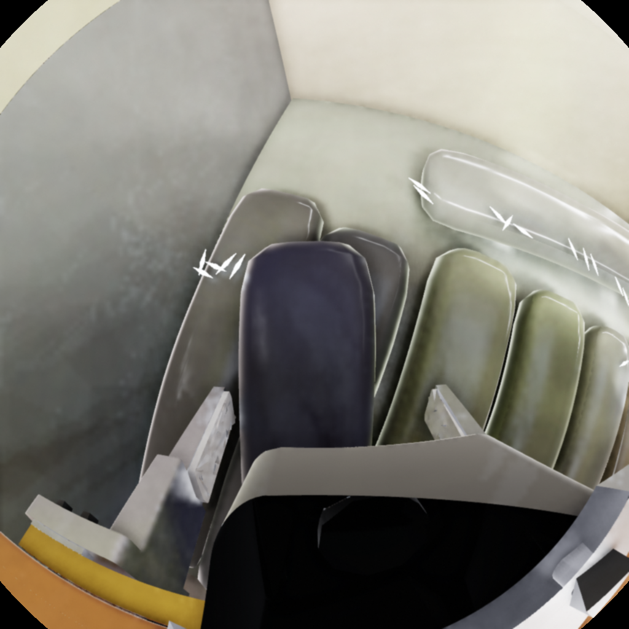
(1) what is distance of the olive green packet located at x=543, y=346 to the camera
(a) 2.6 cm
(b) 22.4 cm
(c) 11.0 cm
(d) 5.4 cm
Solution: c
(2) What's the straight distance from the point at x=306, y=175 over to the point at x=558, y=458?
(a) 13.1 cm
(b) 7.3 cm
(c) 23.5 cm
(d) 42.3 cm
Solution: c
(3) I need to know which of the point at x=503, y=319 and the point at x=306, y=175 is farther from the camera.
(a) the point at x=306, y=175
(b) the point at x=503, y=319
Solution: a
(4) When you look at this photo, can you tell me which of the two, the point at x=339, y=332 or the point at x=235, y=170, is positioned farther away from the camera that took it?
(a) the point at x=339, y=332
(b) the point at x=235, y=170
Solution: b
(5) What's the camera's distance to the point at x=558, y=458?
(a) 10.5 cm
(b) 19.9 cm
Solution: a
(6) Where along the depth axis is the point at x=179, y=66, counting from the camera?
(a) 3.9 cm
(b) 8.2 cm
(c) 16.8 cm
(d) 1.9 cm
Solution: b
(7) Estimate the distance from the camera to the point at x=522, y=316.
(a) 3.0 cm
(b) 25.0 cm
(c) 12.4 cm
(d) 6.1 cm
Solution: c
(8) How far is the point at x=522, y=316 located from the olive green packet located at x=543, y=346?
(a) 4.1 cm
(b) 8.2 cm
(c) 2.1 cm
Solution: c
